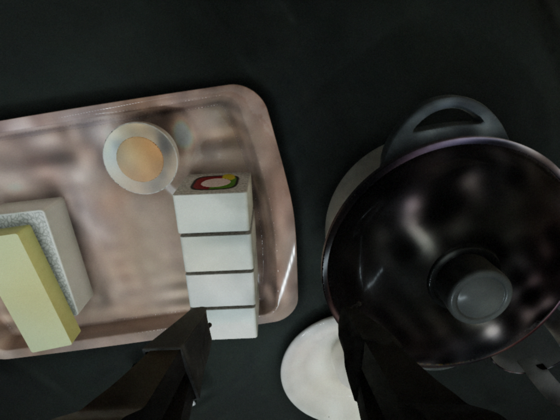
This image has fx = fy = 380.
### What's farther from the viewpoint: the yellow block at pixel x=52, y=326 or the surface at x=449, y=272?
The yellow block at pixel x=52, y=326

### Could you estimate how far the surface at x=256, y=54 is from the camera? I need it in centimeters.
19.8 cm

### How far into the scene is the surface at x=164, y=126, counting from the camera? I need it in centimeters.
20.9 cm

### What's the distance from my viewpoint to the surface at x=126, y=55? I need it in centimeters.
19.7 cm

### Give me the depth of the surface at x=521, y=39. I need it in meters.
0.197 m

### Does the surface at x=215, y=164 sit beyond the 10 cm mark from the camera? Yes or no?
Yes

